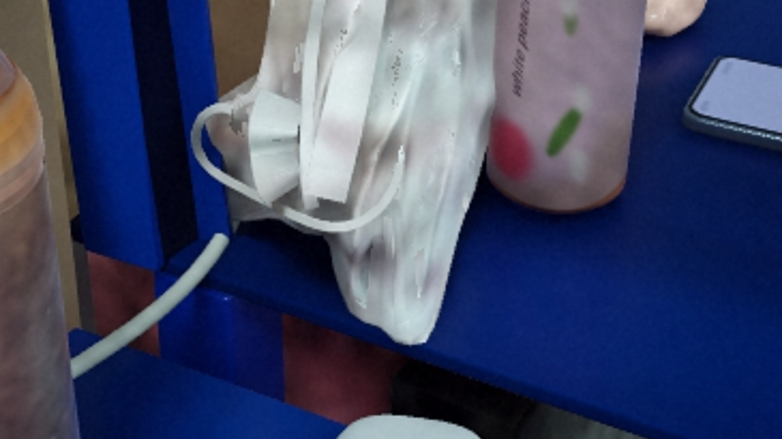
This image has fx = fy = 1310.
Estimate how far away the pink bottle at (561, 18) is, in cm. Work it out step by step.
Real span ≈ 6.0 cm
Edges: (495, 11), (644, 28)
Span in the image = √((644 - 495)² + (28 - 11)²) = 150 px
Distance from the camera = focal length × real span / span in the image = 1310 × 6.0 / 150 = 52.4 cm
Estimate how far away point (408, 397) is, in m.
0.615
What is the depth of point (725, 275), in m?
0.519
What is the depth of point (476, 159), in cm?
54.2
